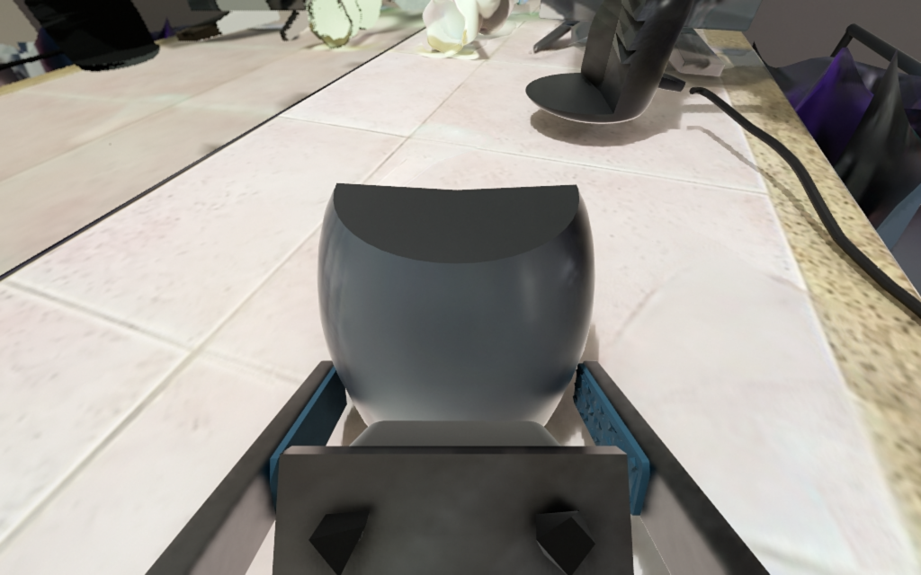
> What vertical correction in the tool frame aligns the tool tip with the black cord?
1.4 inches up.
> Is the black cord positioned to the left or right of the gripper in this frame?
Right.
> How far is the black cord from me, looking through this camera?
About 8.8 inches.
